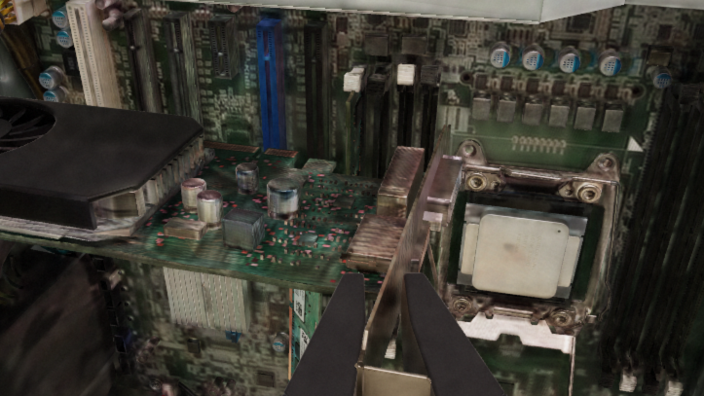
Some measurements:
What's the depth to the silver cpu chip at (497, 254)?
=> About 30.9 centimeters.
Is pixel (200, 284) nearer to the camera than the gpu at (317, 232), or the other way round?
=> The gpu at (317, 232).
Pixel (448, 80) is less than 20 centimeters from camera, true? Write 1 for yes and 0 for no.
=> 0
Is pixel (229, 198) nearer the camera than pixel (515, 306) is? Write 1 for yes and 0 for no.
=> 1
